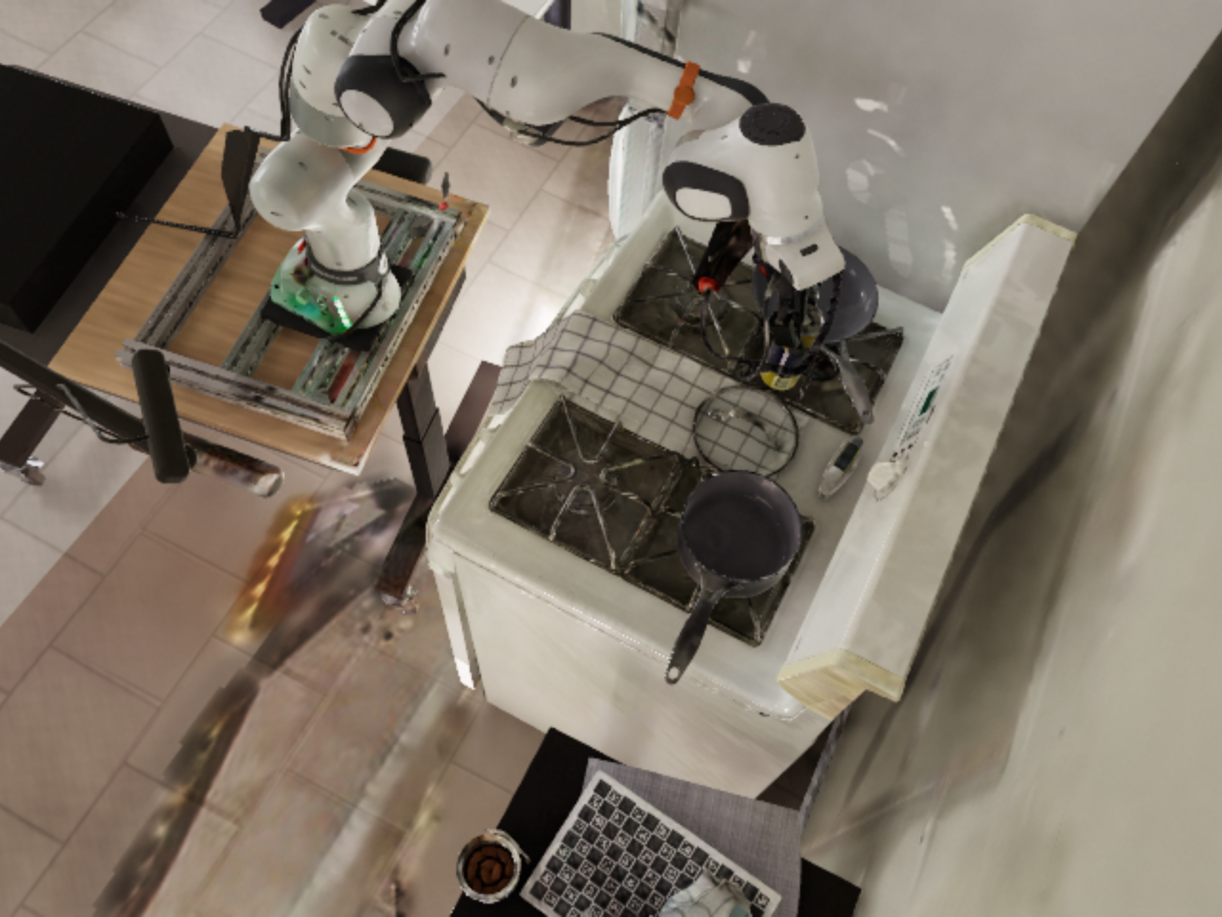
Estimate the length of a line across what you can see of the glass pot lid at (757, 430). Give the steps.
Actual span ≈ 16.7 cm
Edge pixels: (693, 423), (799, 436)
Apparent span = sqrt((799 - 693)^2 + (436 - 423)^2) = 107 px
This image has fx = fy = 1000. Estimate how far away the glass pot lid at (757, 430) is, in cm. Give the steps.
Depth = focal length * actual span / apparent span = 1000 * 16.7 / 107 = 156.1 cm
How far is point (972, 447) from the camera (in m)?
1.268
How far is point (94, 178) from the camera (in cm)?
182.4
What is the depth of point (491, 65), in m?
1.108
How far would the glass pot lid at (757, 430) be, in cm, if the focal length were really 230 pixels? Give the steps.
Depth = focal length * actual span / apparent span = 230 * 16.7 / 107 = 35.9 cm
